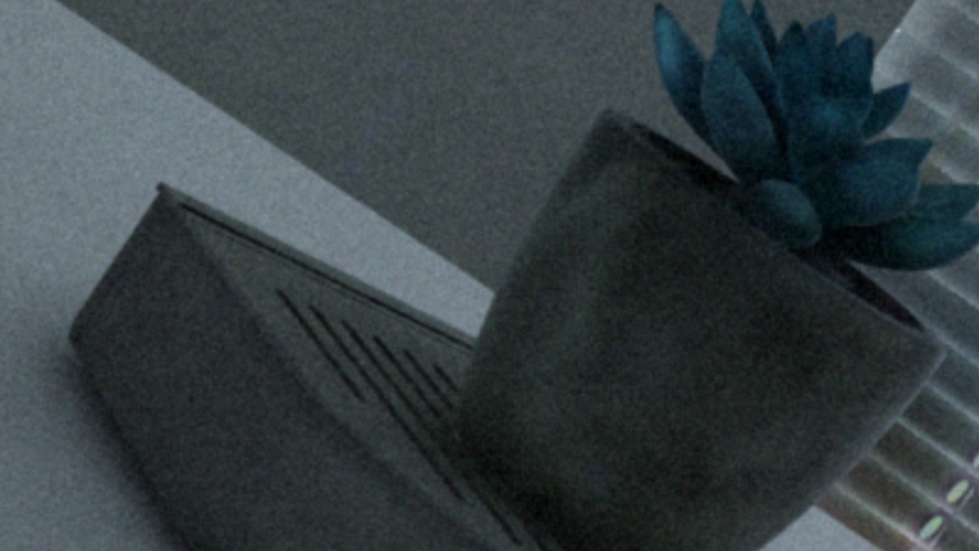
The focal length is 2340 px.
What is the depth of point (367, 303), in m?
0.38
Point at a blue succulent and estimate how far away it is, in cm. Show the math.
Position in the image: (712, 387)
Edges: (548, 191), (911, 400)
Size in the image = √((911 - 548)² + (400 - 191)²) = 419 px
Real size ≈ 5.9 cm
Depth = focal length × real size / size in the image = 2340 × 5.9 / 419 = 32.9 cm
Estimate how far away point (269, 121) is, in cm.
101.4
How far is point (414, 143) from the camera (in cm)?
101.7
